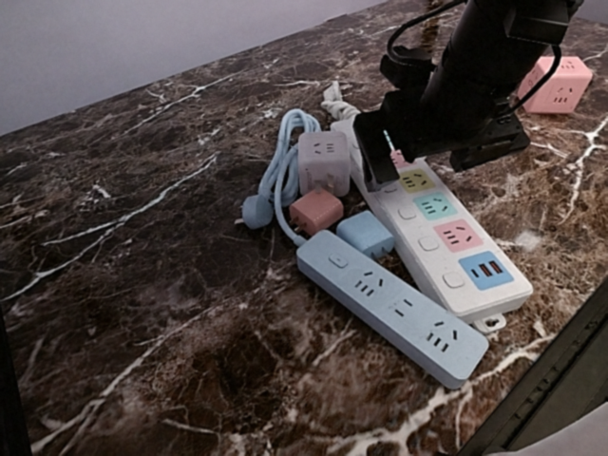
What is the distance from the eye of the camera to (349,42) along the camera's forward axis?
0.727 metres

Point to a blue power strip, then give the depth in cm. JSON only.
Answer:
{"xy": [397, 305], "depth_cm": 29.0}

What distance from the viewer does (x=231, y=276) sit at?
35.3 centimetres

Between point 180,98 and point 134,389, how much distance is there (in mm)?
483

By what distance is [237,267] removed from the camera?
1.183 ft

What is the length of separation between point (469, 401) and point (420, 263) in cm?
11.3

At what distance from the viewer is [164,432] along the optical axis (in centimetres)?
26.3

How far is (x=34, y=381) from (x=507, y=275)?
0.409 m

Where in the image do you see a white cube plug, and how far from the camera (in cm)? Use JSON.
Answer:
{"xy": [322, 158], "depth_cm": 37.9}

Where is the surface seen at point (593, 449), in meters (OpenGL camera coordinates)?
(0.046, -0.035, -0.055)

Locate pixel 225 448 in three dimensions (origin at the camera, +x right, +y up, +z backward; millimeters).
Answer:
(-57, -159, -254)

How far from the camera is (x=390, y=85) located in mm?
595

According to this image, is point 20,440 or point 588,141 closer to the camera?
point 20,440

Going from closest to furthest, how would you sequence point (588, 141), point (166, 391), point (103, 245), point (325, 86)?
point (166, 391), point (103, 245), point (588, 141), point (325, 86)

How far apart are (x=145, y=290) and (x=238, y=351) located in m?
0.120

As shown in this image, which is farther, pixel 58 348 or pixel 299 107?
pixel 299 107

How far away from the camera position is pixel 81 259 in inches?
14.92

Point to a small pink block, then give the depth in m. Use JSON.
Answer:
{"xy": [316, 208], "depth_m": 0.371}

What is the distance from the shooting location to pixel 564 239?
36.1 centimetres

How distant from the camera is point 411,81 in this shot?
0.332 metres
